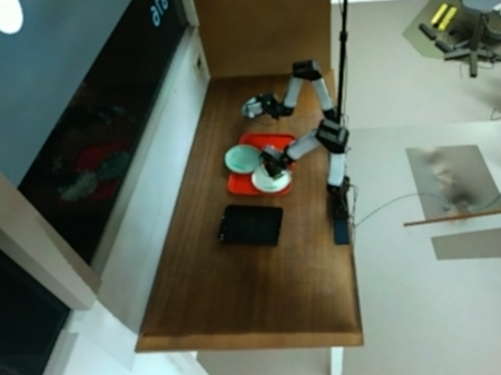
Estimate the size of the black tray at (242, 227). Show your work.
Actual span ≈ 26.7 cm
Opposite edges: (220, 223), (281, 227)
Apparent span = sqrt((281 - 220)^2 + (227 - 223)^2) = 61 px
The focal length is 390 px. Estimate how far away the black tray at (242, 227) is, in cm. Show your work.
Distance = focal length * actual span / apparent span = 390 * 26.7 / 61 = 170.7 cm
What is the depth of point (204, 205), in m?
1.809
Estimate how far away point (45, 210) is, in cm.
101.6
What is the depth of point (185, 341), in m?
1.391
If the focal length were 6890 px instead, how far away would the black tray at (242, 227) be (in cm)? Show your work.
Distance = focal length * actual span / apparent span = 6890 * 26.7 / 61 = 3015.8 cm
